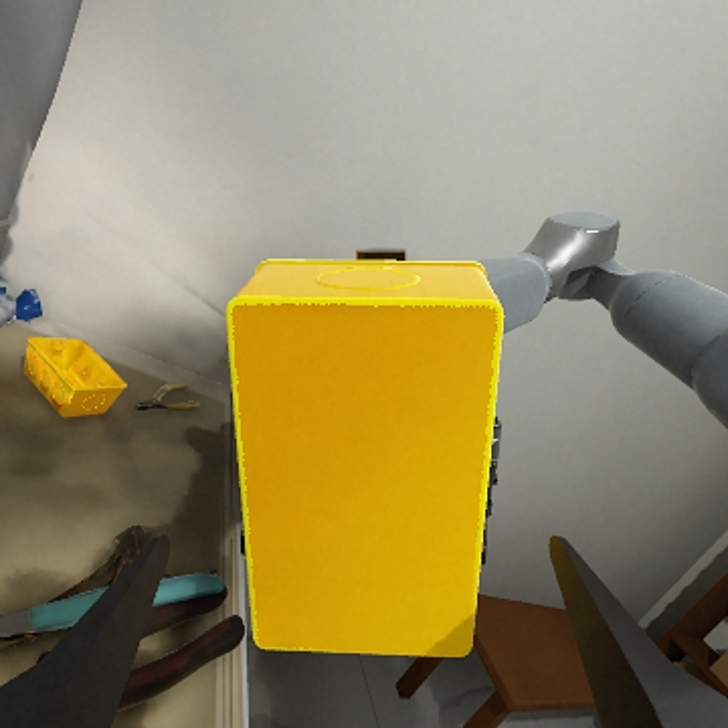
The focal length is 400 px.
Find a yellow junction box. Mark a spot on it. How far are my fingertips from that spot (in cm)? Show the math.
Where the fingertips would meet: pixel (359, 506), depth ≈ 10.3 cm
Yellow junction box: pixel (352, 362), depth ≈ 8.3 cm
Ahead = object depth − fingertip depth = 8.3 − 10.3 = -2.0 cm
Right of the fingertips ≈ -0.1 cm
Down from the fingertips ≈ -3.7 cm
Distance = √(ahead² + right² + down²) = √((-2.0)² + (-0.1)² + (-3.7)²) = 4.2 cm
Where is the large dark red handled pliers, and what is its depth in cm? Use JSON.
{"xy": [176, 668], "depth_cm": 29.4}
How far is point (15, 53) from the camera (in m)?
0.416
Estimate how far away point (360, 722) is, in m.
1.239
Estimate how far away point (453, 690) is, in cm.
155.0
